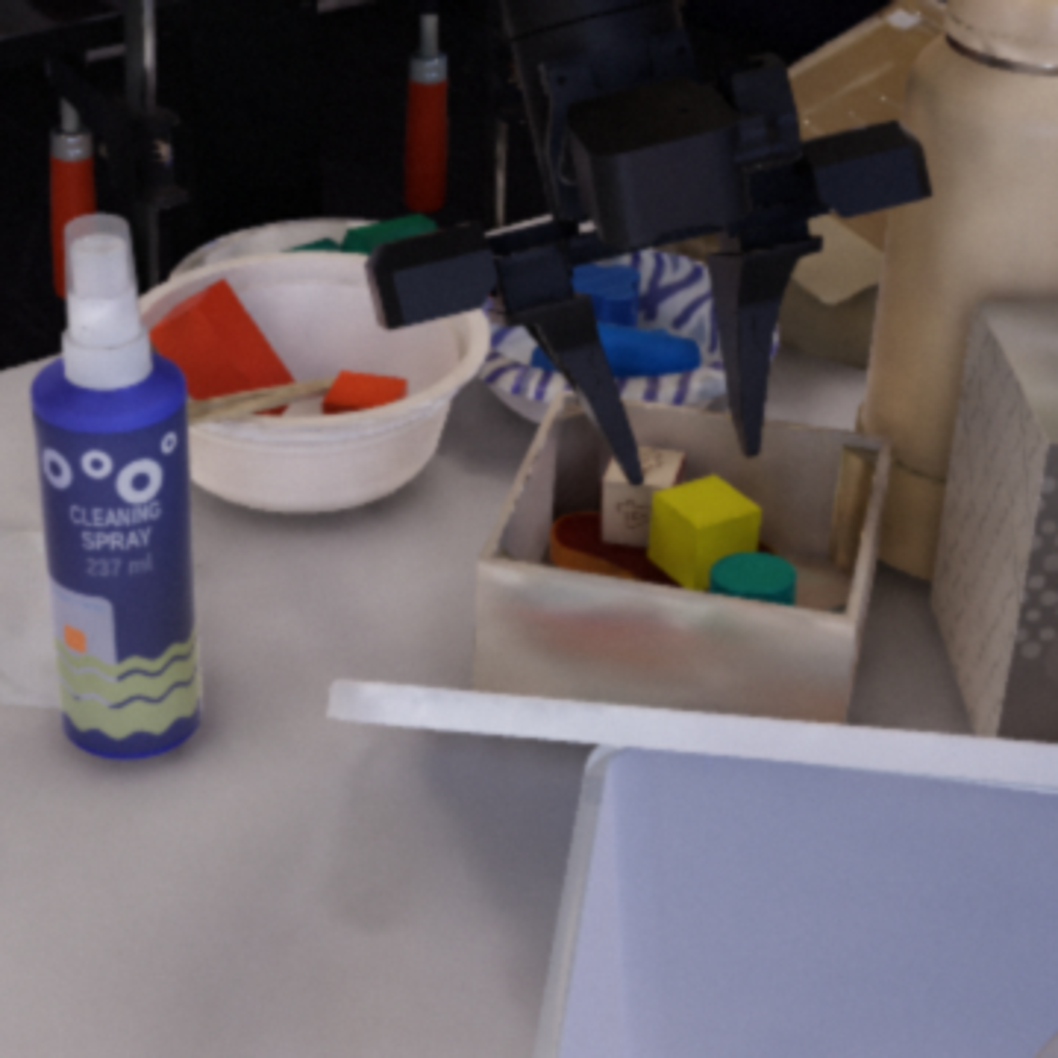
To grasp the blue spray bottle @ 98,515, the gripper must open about 4.9 centimeters.
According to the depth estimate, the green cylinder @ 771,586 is 77.6 centimeters from the camera.
